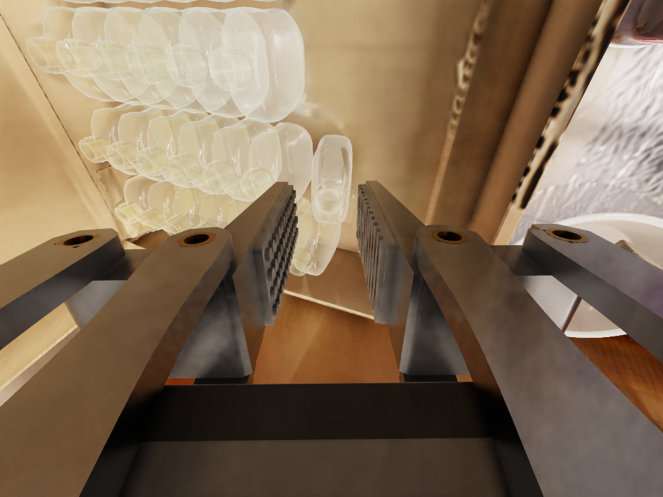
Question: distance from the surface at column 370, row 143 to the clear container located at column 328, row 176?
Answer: 38 millimetres

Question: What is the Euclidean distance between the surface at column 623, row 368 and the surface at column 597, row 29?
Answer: Roughly 153 millimetres in a straight line.

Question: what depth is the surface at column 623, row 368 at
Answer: Looks like 129 millimetres.

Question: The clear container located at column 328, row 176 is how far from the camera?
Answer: I'd estimate 109 millimetres.

